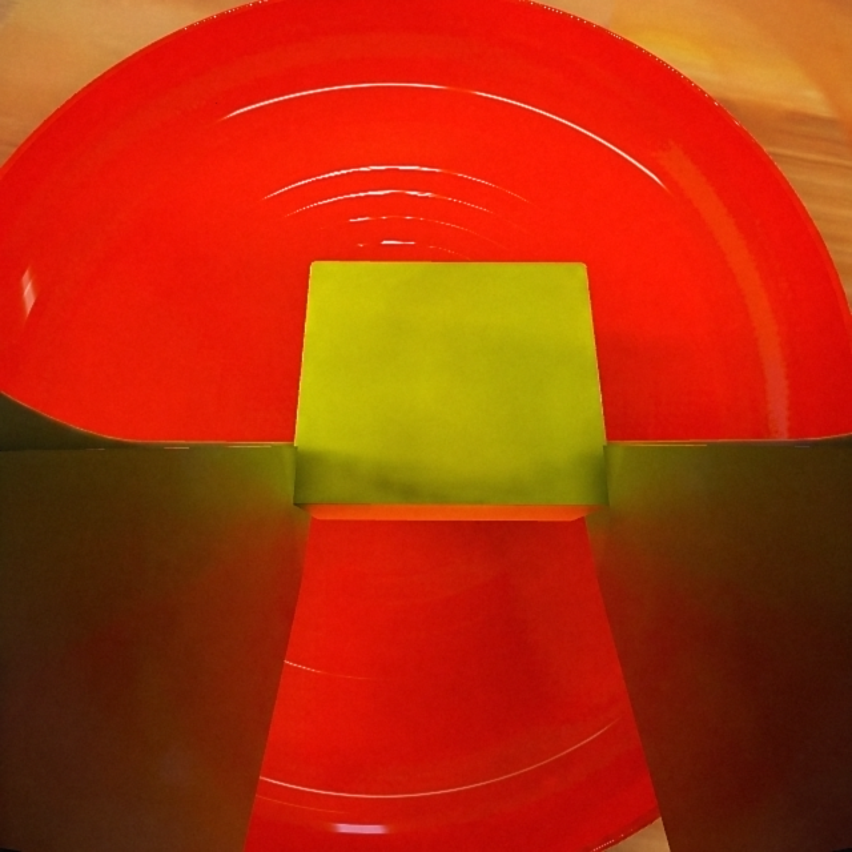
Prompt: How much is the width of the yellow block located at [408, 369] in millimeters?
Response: 40 mm

